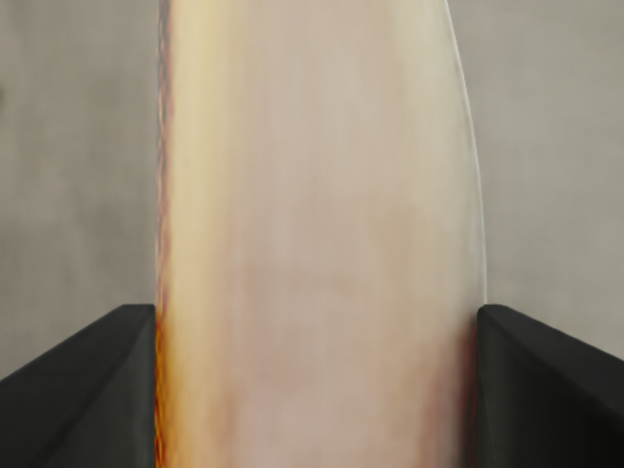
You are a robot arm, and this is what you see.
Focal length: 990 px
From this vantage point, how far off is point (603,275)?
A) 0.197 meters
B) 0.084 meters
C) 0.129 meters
A)
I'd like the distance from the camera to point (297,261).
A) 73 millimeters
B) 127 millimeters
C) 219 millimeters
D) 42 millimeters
A)
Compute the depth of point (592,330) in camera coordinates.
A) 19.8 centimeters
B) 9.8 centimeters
A)
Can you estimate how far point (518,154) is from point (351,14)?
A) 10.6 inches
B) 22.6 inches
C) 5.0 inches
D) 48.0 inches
C)
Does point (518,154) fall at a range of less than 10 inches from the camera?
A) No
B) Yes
B)
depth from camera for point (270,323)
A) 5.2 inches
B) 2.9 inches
B)
